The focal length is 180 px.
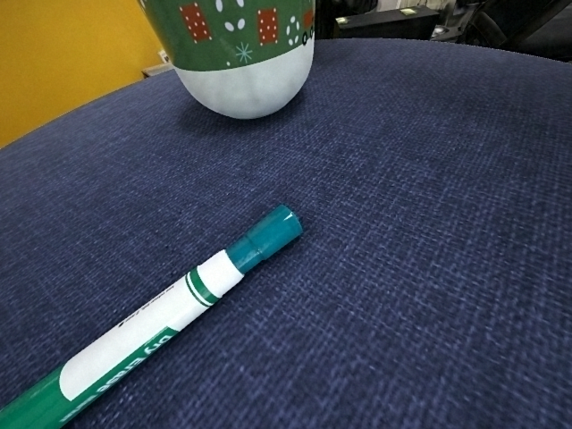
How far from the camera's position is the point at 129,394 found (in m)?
0.068

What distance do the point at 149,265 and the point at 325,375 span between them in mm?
99

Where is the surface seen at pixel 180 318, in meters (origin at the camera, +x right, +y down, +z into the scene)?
(-0.040, 0.040, 0.068)

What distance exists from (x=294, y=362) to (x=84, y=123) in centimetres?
30.9

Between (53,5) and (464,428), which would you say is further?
(53,5)

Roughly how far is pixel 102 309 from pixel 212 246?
0.190ft

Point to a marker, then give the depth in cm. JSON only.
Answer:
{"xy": [186, 300], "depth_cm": 6.8}

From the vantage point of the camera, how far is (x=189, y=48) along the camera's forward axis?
10.7 cm

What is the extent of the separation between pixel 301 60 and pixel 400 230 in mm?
133

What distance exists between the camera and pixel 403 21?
937 mm

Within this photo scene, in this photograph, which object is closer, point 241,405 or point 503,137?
point 241,405

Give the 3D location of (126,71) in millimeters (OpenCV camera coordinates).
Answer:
(-932, -838, 1035)

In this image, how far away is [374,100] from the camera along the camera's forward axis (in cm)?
15.4

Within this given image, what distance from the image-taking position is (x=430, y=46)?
0.198 meters

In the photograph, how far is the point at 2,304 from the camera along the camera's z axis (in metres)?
0.094

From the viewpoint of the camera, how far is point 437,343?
6.5cm

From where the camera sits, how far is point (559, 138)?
10.8cm

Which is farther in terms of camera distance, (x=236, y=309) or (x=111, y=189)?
(x=111, y=189)
